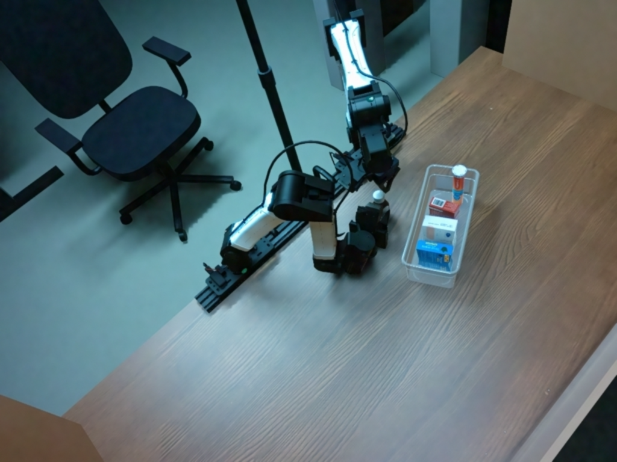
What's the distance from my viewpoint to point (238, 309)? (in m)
About 1.31 metres.
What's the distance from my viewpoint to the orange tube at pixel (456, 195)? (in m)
About 1.30 metres.
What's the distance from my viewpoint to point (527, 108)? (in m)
About 1.49 metres.
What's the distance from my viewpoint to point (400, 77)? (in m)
About 2.77 metres.
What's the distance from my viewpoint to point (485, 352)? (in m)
About 1.12 metres.
